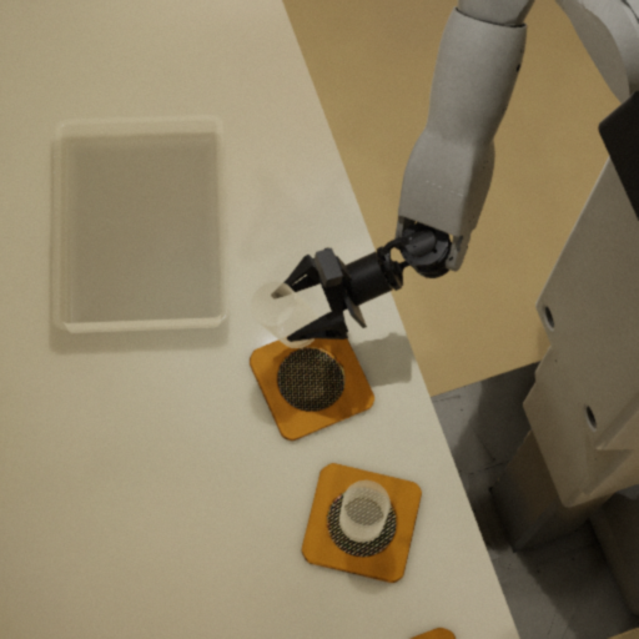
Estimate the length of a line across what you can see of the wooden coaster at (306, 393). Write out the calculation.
Physical size: about 14.5 cm
Edges: (265, 399), (358, 359)
Size in pixels = sqrt((358 - 265)^2 + (399 - 359)^2) = 101 px
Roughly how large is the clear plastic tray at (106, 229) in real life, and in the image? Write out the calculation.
Physical size: about 24.8 cm
Edges: (53, 226), (225, 220)
Size in pixels = sqrt((225 - 53)^2 + (226 - 220)^2) = 172 px
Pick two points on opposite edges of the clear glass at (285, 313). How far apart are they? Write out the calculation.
Physical size: about 6.2 cm
Edges: (269, 331), (301, 298)
Size in pixels = sqrt((301 - 269)^2 + (331 - 298)^2) = 46 px
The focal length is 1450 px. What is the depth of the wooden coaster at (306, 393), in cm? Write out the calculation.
Depth = focal length * physical size / size in pixels = 1450 * 14.5 / 101 = 208.2 cm
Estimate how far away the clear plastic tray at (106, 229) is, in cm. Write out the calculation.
Depth = focal length * physical size / size in pixels = 1450 * 24.8 / 172 = 209.1 cm
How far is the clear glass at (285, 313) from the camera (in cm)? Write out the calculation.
Depth = focal length * physical size / size in pixels = 1450 * 6.2 / 46 = 195.4 cm
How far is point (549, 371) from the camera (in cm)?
188.5
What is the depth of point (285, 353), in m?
2.099
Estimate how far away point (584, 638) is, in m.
2.491
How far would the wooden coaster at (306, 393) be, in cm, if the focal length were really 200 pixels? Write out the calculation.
Depth = focal length * physical size / size in pixels = 200 * 14.5 / 101 = 28.7 cm
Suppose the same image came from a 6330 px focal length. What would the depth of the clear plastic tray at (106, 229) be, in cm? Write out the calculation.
Depth = focal length * physical size / size in pixels = 6330 * 24.8 / 172 = 912.7 cm
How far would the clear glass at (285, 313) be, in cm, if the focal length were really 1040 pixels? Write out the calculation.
Depth = focal length * physical size / size in pixels = 1040 * 6.2 / 46 = 140.2 cm
